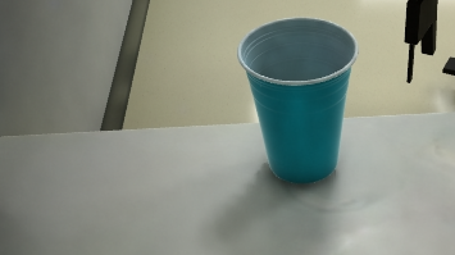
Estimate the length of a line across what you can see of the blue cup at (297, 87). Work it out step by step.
True size ≈ 13.9 cm
Opposite edges: (297, 17), (297, 183)
Size in the image = 183 − 17 = 166 px
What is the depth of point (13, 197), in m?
0.635
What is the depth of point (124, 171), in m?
0.659
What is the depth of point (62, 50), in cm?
161.2
